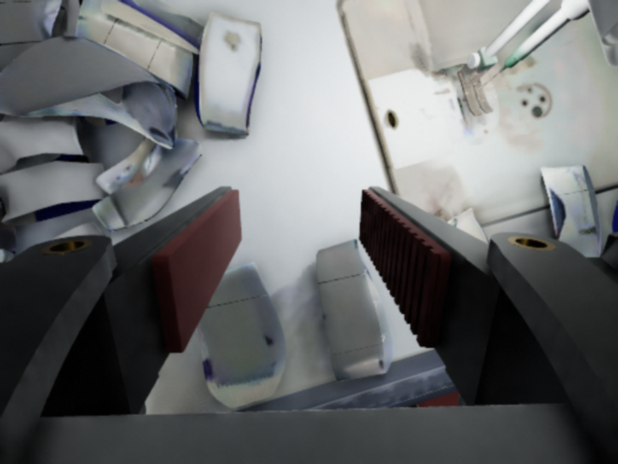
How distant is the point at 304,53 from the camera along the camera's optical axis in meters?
0.227

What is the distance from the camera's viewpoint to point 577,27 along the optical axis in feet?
0.770

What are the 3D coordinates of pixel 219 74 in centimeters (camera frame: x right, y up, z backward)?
(-5.7, 10.0, -19.4)

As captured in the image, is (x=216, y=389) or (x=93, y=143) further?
(x=93, y=143)

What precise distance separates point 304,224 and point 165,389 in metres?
0.150

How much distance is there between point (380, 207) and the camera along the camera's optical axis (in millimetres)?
94

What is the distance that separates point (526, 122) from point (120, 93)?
29.0 cm

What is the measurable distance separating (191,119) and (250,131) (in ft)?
0.142

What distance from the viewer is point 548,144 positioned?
0.753ft

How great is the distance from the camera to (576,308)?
0.095 ft

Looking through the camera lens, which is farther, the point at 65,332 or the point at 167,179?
the point at 167,179

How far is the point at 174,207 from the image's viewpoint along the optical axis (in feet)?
0.715

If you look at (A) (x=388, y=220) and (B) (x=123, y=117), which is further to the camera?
(B) (x=123, y=117)

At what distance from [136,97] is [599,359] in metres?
0.243

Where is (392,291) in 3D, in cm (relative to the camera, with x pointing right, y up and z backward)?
(2.3, -1.6, -8.3)

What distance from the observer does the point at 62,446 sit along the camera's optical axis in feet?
0.068

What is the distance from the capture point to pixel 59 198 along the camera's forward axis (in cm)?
19.1
